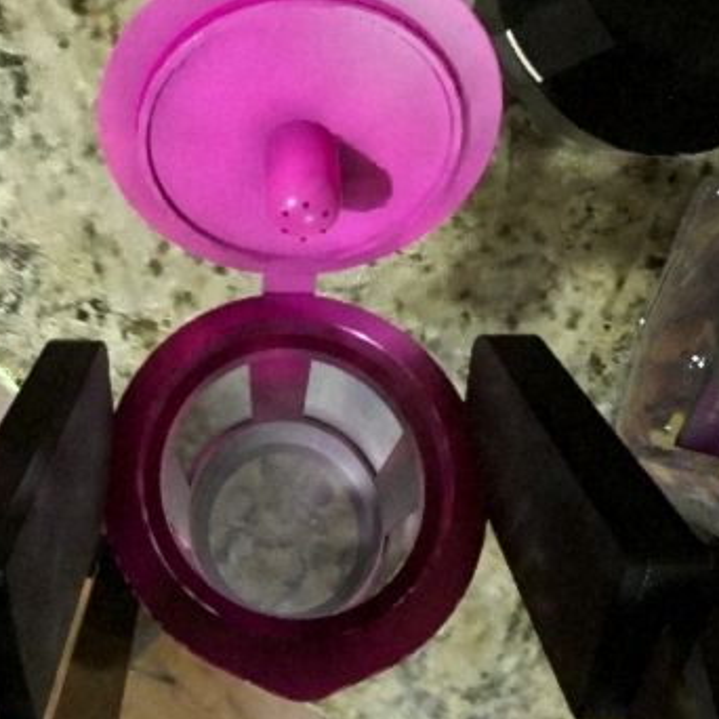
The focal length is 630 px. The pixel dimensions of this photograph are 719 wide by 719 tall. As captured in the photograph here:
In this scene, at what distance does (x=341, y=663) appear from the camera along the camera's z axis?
0.264 feet

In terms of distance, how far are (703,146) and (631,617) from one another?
0.711 ft

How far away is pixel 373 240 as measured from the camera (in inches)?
3.57

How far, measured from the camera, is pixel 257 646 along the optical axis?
79mm

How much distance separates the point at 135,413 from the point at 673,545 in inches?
2.50

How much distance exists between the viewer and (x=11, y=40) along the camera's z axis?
0.639 ft

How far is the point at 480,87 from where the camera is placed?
7.4cm

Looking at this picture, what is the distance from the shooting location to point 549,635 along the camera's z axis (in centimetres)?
7.4

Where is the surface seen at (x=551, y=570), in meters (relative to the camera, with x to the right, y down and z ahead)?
(0.017, 0.019, 0.072)

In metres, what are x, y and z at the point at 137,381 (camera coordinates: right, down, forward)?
(-0.034, 0.002, 0.090)

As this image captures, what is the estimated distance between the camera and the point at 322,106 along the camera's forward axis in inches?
2.81

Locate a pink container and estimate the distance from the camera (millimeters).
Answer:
(244, 524), 126 millimeters

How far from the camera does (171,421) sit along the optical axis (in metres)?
0.094

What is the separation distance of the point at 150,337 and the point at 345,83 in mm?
196

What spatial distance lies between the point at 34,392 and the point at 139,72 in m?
0.039
